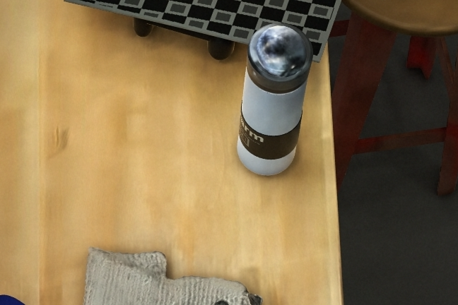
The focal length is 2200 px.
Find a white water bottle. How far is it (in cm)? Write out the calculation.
Position in the image: (278, 135)
Edges: (239, 118), (300, 127)
Size in pixels = √((300 − 239)² + (127 − 118)²) = 62 px
Physical size ≈ 7.2 cm
Depth = focal length × physical size ÷ size in pixels = 2200 × 7.2 ÷ 62 = 255.5 cm
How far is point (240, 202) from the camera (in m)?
2.65
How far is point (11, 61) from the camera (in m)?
2.71
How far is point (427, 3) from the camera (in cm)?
314.3
